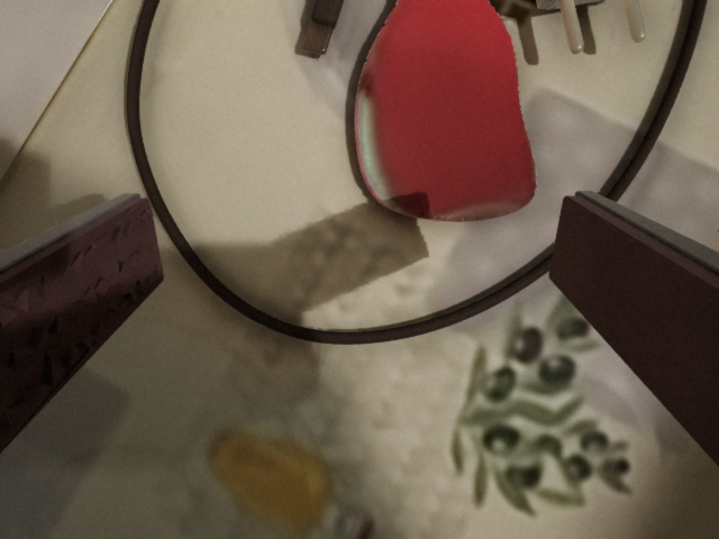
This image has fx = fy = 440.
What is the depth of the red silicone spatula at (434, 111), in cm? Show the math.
Actual span ≈ 5.3 cm
Opposite edges: (355, 111), (522, 111)
Span in the image = 522 - 355 = 167 px
Depth = focal length × actual span / span in the image = 440 × 5.3 / 167 = 14.0 cm
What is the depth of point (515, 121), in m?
0.137
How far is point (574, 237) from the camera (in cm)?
8.8
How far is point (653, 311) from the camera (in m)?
0.064
